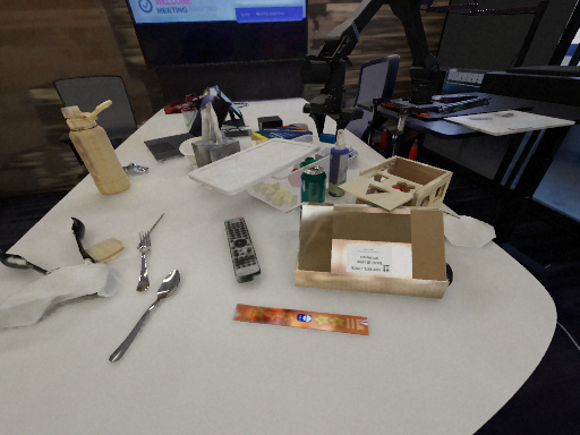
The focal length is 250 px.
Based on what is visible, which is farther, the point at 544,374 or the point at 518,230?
the point at 518,230

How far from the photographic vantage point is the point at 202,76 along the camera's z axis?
199.9cm

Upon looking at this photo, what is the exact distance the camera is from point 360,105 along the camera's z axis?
1.158 m

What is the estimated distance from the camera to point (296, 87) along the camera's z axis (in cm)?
217.9

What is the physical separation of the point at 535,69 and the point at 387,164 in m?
1.108

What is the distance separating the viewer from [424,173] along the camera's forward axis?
56.6 centimetres

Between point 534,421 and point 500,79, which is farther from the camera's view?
point 500,79

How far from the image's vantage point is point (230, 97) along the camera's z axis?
2123mm

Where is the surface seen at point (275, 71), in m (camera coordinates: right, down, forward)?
(-0.120, -1.230, 2.082)

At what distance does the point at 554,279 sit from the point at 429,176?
58.86 inches

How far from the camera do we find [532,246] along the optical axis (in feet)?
5.272

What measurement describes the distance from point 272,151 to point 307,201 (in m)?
0.210

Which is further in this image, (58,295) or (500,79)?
(500,79)

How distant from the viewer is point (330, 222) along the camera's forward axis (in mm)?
451

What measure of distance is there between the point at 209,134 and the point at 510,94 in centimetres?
137.8

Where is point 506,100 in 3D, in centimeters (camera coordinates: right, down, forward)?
(96.6, -52.2, 109.6)

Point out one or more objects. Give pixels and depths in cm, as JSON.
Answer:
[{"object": "brown container", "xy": [387, 247], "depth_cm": 42.9}, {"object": "wooden shape sorter", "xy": [432, 185], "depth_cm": 48.2}, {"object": "metal fork", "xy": [145, 286], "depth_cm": 47.5}, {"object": "orange strip", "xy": [321, 323], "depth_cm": 39.5}, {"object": "white container lid", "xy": [213, 173], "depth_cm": 63.3}, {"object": "white slab", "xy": [496, 122], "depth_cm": 76.5}]

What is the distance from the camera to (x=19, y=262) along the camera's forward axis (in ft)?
1.651
